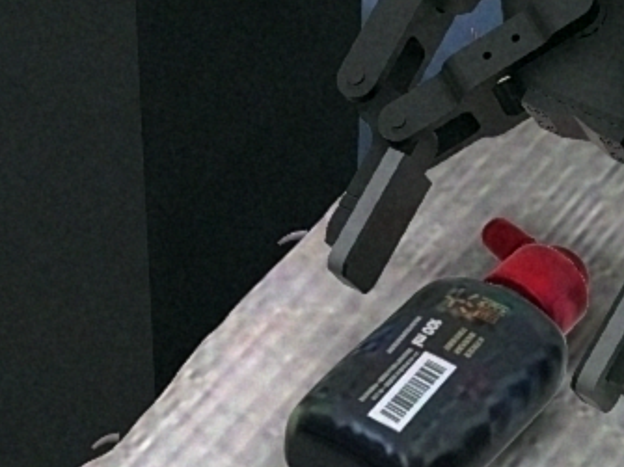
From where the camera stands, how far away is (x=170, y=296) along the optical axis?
97.4 cm

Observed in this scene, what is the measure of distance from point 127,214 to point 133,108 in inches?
2.13

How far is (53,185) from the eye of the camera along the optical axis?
0.959m

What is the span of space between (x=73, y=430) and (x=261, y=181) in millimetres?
142

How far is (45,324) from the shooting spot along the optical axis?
3.335 feet

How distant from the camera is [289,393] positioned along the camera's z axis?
2.292 feet

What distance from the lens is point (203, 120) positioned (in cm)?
94.0

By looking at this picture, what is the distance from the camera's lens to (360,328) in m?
0.719

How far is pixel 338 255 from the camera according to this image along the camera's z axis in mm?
680

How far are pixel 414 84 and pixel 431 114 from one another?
0.103 feet

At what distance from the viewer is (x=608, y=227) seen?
0.753 meters

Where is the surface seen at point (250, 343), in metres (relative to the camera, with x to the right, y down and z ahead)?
(-0.018, 0.032, 0.714)

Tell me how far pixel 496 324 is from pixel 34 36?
29.9 centimetres

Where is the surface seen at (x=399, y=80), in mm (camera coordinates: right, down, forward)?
(25, -44, 713)
